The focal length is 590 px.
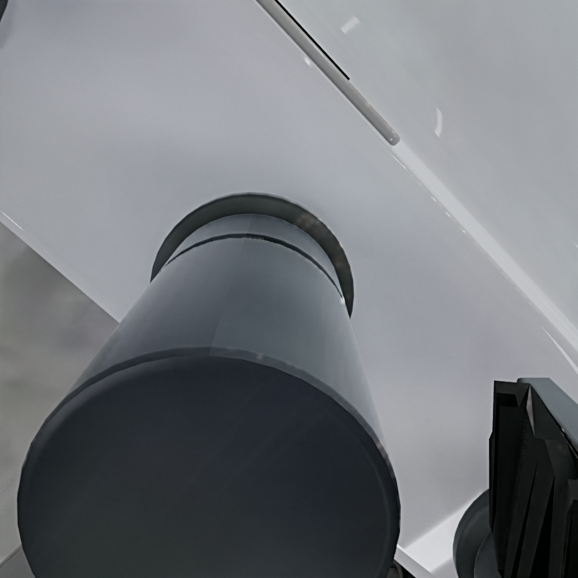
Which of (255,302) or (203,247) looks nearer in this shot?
(255,302)

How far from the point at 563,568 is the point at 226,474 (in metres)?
0.031

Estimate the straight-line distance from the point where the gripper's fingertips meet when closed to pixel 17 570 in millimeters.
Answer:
482

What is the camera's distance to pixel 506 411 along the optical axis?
0.063m

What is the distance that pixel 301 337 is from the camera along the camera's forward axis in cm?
6.4

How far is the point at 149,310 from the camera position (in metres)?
0.071

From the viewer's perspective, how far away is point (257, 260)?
3.42 inches

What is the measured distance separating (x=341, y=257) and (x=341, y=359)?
0.210 feet

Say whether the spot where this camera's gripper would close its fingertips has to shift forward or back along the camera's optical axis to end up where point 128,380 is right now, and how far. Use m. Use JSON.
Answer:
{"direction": "back", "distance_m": 0.017}

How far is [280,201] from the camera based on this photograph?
0.125 m

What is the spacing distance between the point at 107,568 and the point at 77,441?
0.015 meters

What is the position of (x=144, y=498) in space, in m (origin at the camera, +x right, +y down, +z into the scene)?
(-0.014, 0.021, 0.058)

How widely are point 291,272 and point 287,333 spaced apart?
25 mm

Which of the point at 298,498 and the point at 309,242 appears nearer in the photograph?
the point at 298,498

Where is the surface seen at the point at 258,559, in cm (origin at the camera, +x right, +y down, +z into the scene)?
(-0.3, 2.8, 6.0)

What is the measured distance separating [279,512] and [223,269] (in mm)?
35

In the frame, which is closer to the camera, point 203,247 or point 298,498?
point 298,498

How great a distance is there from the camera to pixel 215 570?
61 millimetres

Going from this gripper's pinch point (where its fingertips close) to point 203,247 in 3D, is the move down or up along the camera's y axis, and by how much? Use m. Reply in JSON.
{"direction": "up", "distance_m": 0.027}

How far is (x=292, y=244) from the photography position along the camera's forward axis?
0.344ft

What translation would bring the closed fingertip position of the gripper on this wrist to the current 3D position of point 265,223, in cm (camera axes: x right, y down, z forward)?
(0.3, -3.3, 4.3)

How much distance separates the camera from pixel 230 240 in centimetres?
9.9

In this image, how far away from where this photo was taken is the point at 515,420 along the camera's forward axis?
0.204ft

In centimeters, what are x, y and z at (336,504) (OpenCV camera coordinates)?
(0.5, 2.1, 5.8)

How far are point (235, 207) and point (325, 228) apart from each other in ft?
0.066
